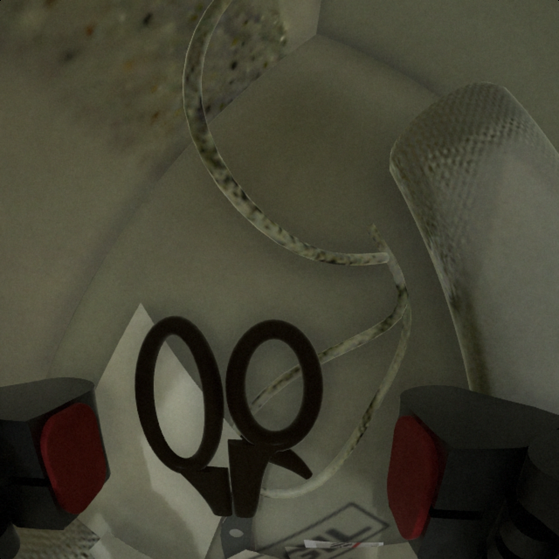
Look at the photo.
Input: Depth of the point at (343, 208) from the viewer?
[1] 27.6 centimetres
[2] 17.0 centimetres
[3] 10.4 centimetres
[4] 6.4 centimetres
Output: [3] 10.4 centimetres
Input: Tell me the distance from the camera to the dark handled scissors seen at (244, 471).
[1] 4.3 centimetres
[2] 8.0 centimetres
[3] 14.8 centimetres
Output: [2] 8.0 centimetres
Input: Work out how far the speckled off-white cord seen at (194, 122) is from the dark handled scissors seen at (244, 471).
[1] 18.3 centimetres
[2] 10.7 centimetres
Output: [2] 10.7 centimetres
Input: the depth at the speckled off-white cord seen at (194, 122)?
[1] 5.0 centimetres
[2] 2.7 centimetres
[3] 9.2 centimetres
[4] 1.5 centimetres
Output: [1] 5.0 centimetres
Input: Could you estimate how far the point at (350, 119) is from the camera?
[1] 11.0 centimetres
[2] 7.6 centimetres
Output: [1] 11.0 centimetres
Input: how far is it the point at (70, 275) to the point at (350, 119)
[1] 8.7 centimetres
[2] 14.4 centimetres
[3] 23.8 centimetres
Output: [2] 14.4 centimetres
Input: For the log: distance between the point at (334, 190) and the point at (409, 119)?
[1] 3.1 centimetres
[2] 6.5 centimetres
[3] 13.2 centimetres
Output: [2] 6.5 centimetres
